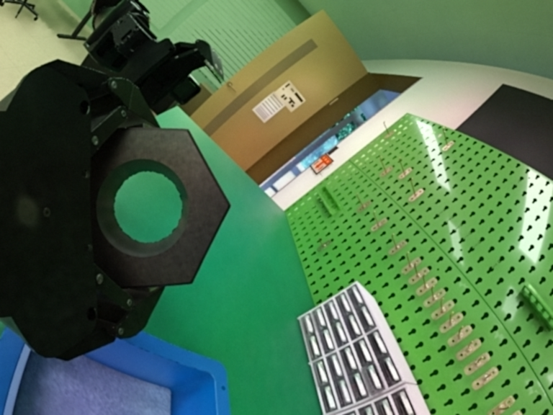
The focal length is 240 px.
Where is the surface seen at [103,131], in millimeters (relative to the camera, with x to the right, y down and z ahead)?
(-75, -33, 83)

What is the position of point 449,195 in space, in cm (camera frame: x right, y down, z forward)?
(65.9, -4.5, 76.5)

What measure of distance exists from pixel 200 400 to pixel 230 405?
0.450 ft

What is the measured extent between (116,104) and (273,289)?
2.297ft

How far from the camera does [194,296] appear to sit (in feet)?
1.420

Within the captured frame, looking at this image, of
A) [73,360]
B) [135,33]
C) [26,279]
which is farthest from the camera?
[135,33]

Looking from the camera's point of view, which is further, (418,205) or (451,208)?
(418,205)

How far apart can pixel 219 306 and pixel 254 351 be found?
12.4 centimetres

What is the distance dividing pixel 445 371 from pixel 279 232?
0.890 m

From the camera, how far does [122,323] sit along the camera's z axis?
0.088 m

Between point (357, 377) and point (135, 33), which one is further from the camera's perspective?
point (357, 377)

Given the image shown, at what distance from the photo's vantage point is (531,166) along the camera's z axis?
0.589 metres

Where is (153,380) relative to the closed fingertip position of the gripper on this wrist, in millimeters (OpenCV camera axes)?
(-72, 222, 72)

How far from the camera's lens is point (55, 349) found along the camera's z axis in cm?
4.1

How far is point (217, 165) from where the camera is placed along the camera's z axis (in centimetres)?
103.9

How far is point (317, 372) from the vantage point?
0.537 meters

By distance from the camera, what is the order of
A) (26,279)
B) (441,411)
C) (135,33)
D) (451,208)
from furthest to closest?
(451,208) > (441,411) > (135,33) > (26,279)

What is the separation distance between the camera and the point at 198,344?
0.355m

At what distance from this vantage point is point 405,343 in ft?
1.850

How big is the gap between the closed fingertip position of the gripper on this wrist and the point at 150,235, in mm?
330

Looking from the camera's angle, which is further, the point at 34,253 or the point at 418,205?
the point at 418,205

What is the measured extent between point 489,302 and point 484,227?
0.843 ft

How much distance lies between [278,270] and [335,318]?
28.8 centimetres

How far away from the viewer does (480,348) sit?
396mm

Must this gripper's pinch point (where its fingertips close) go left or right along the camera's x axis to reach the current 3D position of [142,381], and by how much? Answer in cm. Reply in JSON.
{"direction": "left", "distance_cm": 8.7}

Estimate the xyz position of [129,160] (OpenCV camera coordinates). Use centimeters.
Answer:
(-7.6, -2.4, 10.8)

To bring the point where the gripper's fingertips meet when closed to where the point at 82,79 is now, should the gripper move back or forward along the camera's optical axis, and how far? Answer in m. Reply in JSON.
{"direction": "back", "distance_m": 0.087}
